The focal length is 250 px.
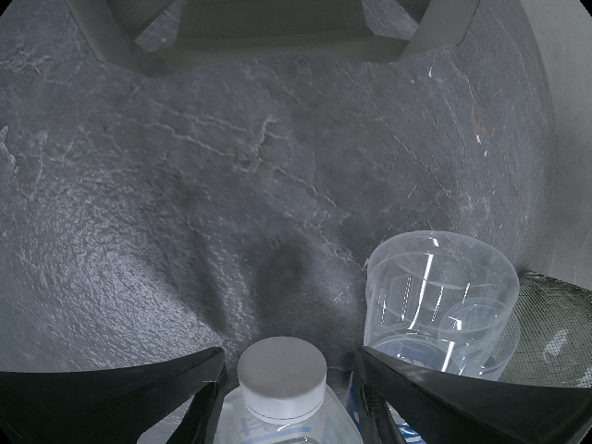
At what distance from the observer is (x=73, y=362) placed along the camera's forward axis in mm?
72

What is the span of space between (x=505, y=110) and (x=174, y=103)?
0.22m

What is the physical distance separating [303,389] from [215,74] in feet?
0.34

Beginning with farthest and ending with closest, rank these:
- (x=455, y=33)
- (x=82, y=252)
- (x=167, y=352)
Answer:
(x=167, y=352), (x=82, y=252), (x=455, y=33)

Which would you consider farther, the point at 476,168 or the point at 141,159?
the point at 476,168

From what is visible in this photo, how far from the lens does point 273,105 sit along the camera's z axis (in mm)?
81

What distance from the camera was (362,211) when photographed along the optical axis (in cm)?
10.4

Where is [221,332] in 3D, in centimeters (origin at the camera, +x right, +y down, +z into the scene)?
(-3.2, 4.7, 9.6)

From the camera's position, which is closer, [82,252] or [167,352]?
[82,252]

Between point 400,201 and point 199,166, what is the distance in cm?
8.9

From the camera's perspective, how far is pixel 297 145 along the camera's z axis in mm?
88

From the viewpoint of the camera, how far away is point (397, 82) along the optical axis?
0.10 metres

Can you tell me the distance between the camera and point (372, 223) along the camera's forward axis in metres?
0.11

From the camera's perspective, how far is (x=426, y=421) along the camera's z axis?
0.03 m

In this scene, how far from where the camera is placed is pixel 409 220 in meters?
0.12

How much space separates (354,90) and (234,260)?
0.08m

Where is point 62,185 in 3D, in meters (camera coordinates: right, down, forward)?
(-0.084, -0.013, 0.060)
